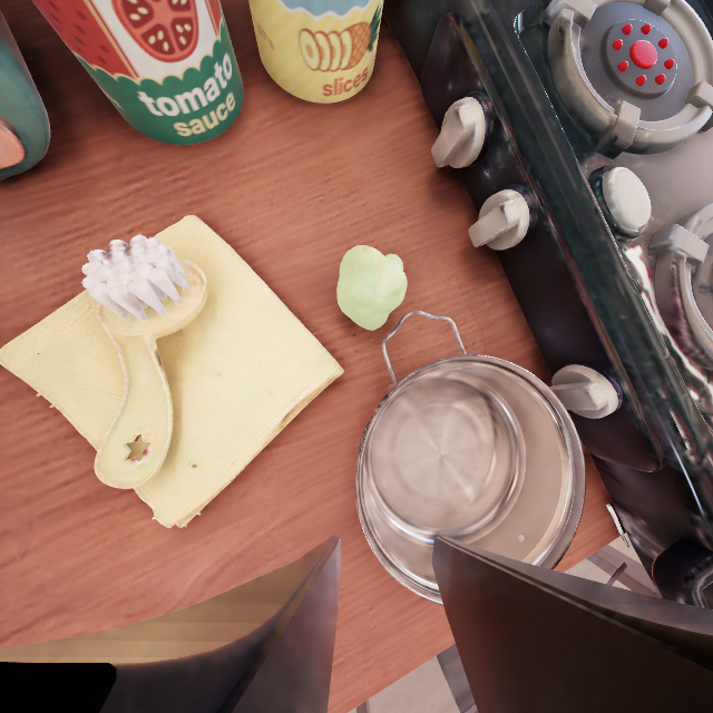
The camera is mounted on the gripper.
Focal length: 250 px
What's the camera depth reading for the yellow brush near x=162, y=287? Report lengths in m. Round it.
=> 0.09 meters
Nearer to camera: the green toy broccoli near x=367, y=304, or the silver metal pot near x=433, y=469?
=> the green toy broccoli
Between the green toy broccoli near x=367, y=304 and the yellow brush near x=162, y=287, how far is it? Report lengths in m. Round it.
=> 0.08 meters
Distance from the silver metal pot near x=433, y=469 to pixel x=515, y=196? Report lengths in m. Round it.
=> 0.13 meters
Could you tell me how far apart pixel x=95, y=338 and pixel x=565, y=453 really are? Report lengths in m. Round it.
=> 0.21 meters
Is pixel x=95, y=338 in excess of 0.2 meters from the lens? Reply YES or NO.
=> NO
